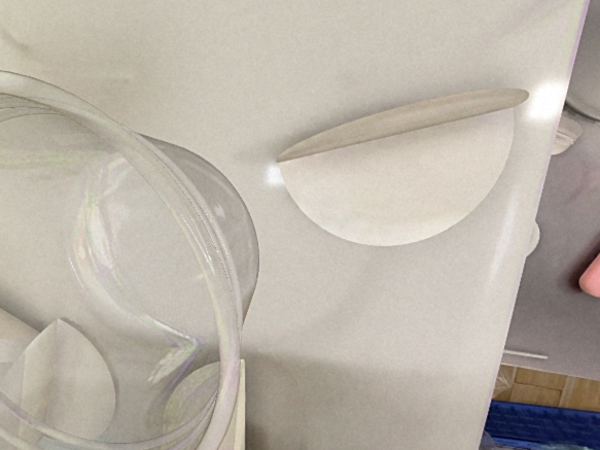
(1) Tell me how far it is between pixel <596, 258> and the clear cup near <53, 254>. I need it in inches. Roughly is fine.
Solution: 17
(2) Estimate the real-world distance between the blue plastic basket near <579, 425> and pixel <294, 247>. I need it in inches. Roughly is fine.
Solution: 61
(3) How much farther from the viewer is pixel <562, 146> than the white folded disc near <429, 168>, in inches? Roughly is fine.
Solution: 9
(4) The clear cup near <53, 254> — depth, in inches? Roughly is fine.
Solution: 3
